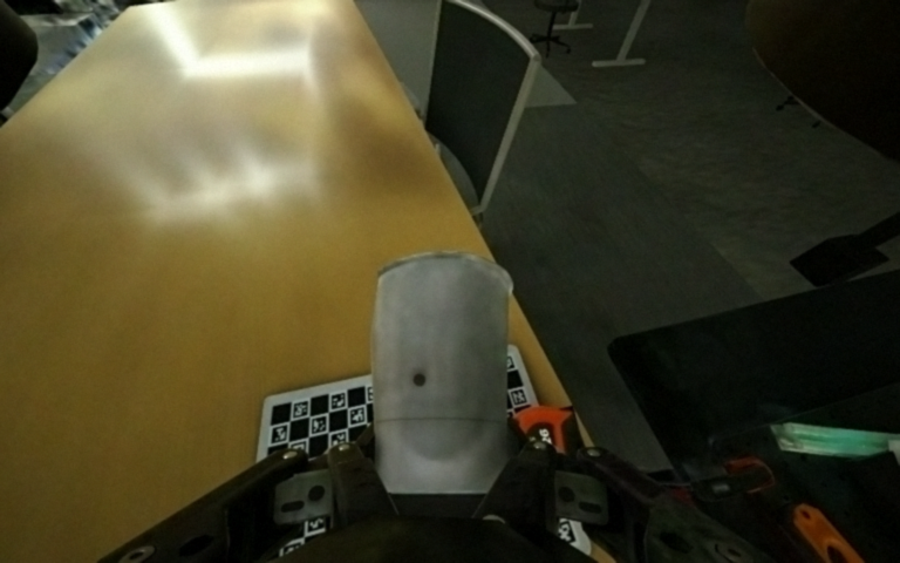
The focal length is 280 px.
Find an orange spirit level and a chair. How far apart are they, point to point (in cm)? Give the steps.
Orange spirit level: pixel (824, 535), depth ~ 26.9 cm
Chair: pixel (479, 42), depth ~ 70.7 cm
Difference across the image ~ 89.3 cm
Depth difference = 70.7 - 26.9 = 43.8 cm
Total distance = sqrt(difference across the image**2 + depth difference**2) = sqrt(89.3**2 + 43.8**2) = 99.5 cm
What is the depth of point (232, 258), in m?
0.427
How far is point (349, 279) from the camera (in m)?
0.411
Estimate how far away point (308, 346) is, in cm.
35.4
